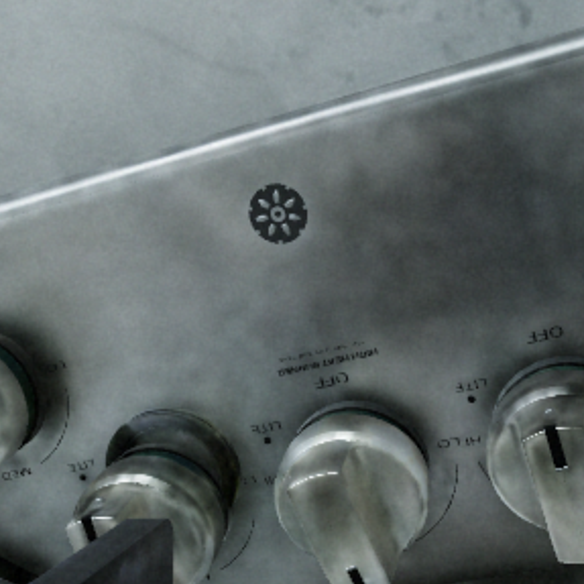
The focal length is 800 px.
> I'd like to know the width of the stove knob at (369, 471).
Approx. 43 millimetres
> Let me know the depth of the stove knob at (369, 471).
Approx. 210 millimetres
